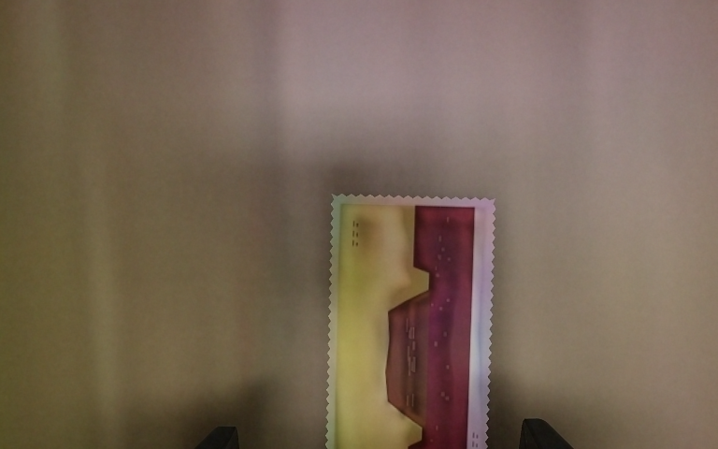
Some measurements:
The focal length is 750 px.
In the real scene, the spot at pixel (270, 238) and the spot at pixel (414, 256) are separated by 28 millimetres, point to point.
The distance between the camera and the spot at pixel (3, 137) comes out to 147 millimetres.
The spot at pixel (251, 322) is at a depth of 146 millimetres.
The z-distance from the camera to the spot at pixel (270, 238) is 145 millimetres.
The range from the camera to the spot at pixel (143, 316) is 147 millimetres.
Taking depth into account, the spot at pixel (644, 4) and the spot at pixel (3, 137) are 124 millimetres apart.
The 3D distance between the spot at pixel (251, 322) and the spot at pixel (143, 316) comes to 21 millimetres.
The photo places the spot at pixel (414, 256) at a depth of 141 millimetres.
